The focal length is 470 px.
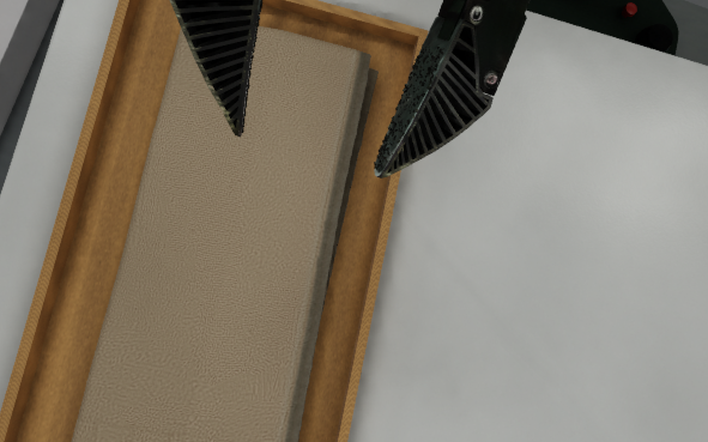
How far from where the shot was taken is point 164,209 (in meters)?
0.395

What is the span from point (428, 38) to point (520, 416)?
0.365 meters

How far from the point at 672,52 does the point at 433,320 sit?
95.9 centimetres

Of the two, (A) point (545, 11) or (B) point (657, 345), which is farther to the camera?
(A) point (545, 11)

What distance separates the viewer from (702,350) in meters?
0.448

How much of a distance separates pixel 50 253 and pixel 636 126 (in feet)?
1.783

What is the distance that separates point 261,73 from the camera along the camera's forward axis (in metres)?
0.402

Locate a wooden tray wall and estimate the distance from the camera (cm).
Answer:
(66, 223), 38.8 cm

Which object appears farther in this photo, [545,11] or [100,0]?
[545,11]

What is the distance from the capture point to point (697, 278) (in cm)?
45.6

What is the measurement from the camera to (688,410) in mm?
440

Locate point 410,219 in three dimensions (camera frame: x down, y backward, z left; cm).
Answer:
(-0.1, -43.7, -5.3)

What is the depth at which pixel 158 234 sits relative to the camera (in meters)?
0.393

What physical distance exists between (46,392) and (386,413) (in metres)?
0.274

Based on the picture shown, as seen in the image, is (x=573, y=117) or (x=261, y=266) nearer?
(x=261, y=266)

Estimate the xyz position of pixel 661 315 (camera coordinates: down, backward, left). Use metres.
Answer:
(0.093, -0.448, -0.304)

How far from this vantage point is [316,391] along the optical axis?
0.405 m

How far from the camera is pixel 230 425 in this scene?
372 millimetres
